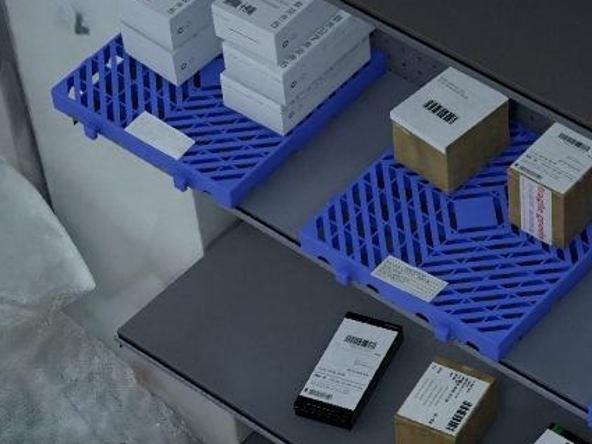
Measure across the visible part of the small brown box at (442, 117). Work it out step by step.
True size: about 12.0 cm
Opposite edges: (420, 89), (482, 168)
Size in pixels = sqrt((482 - 420)^2 + (168 - 89)^2) = 100 px
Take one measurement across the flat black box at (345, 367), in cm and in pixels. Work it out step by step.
True size: about 8.7 cm
Opposite edges: (322, 354), (377, 386)
Size in pixels = sqrt((377 - 322)^2 + (386 - 354)^2) = 64 px
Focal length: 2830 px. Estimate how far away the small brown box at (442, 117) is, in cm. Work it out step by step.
Distance = focal length * true size / size in pixels = 2830 * 12.0 / 100 = 339.6 cm
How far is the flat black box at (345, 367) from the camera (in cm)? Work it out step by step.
Distance = focal length * true size / size in pixels = 2830 * 8.7 / 64 = 384.7 cm
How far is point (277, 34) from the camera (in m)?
3.35
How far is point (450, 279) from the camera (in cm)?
328.7
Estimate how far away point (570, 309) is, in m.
3.29
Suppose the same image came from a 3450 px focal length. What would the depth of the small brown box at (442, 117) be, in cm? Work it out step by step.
Distance = focal length * true size / size in pixels = 3450 * 12.0 / 100 = 414.0 cm
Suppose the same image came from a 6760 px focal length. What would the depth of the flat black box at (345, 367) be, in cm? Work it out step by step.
Distance = focal length * true size / size in pixels = 6760 * 8.7 / 64 = 918.9 cm
